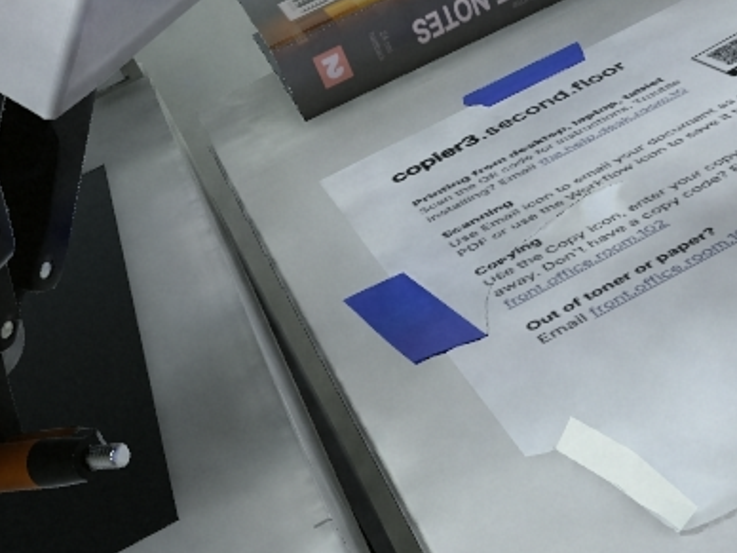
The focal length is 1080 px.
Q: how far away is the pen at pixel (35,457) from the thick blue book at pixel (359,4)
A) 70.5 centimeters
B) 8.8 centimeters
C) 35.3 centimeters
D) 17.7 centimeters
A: C
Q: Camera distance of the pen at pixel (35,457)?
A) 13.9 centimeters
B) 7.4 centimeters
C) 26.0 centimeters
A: C
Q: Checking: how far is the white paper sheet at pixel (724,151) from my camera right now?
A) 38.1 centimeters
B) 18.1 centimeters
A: A
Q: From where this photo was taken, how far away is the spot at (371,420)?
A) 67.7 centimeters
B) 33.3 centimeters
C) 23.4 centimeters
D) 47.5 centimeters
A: B
